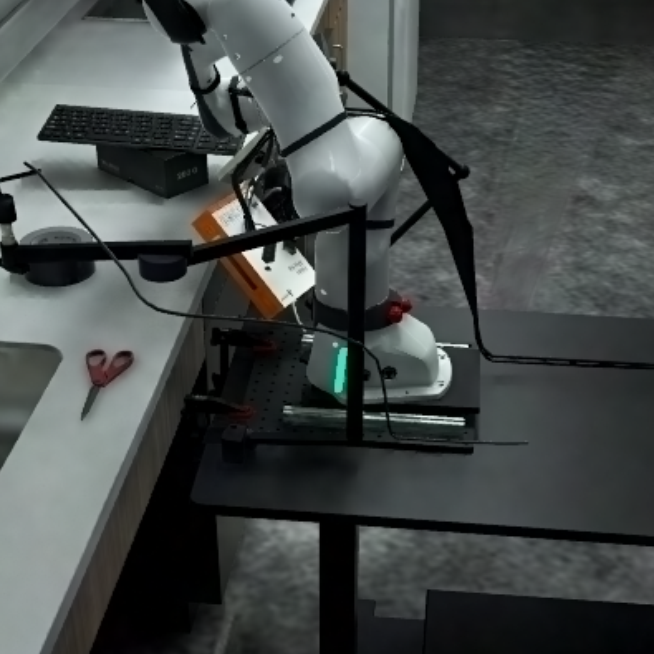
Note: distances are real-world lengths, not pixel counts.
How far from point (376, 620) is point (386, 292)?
859 mm

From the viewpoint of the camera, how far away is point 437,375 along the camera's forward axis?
1996 mm

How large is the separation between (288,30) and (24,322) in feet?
1.97

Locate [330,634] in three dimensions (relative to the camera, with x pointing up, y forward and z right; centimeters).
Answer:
(-53.5, 223.6, 0.6)

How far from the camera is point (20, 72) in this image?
9.673ft

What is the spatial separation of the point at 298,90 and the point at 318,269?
26.9 centimetres

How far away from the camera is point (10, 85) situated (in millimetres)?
2876

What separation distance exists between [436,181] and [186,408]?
1.653ft

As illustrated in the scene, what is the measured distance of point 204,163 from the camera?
2.40 meters

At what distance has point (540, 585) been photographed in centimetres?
275.4

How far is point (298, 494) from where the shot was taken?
182.9 centimetres

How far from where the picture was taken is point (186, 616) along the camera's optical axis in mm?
2605

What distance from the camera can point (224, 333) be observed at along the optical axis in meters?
2.13

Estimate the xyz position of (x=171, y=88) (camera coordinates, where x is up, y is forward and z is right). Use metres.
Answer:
(0.509, 2.859, -0.334)

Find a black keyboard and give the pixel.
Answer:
[90,123]
